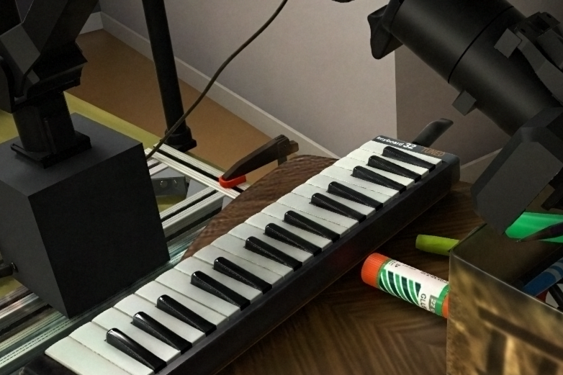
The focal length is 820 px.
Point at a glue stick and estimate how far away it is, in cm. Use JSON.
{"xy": [391, 281], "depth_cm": 63.3}
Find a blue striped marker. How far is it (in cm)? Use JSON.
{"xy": [554, 273], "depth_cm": 57.0}
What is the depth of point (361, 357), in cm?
59.1
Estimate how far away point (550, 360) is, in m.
0.48
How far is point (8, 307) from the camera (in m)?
0.94
